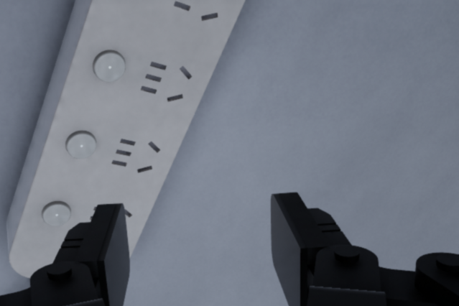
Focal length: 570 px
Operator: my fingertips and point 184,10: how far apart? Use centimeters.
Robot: 13.3 cm.
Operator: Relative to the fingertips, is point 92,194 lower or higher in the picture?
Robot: Higher.
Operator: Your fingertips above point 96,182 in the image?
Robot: No.
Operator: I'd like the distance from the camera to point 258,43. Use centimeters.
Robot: 30.9 cm.
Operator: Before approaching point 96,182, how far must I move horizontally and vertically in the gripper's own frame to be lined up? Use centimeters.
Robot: Left by 4.8 cm, then down by 3.0 cm.
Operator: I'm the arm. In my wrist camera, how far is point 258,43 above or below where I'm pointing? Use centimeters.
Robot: Up by 3.5 cm.
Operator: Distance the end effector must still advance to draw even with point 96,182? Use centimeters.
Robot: 13.2 cm.
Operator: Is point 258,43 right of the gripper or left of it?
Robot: Right.
